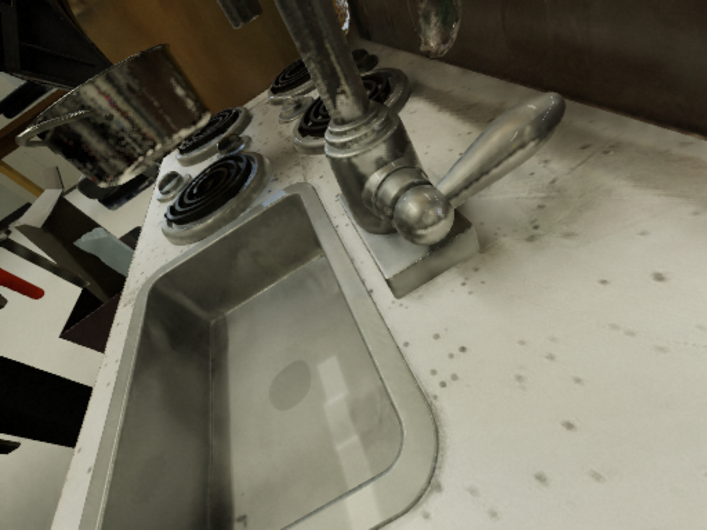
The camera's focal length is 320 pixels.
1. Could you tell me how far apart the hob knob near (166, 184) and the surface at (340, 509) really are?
About 42.9 cm
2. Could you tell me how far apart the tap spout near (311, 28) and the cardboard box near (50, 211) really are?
About 104.5 cm
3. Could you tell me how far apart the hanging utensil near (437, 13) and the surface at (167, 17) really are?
About 46.2 cm
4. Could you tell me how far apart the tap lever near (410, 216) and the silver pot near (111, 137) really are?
About 23.4 cm
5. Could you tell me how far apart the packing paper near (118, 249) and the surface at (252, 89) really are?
About 75.0 cm
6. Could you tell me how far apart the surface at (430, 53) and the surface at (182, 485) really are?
About 30.8 cm
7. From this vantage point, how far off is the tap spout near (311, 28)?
About 11.5 cm
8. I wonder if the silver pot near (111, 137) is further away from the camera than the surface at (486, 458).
Yep
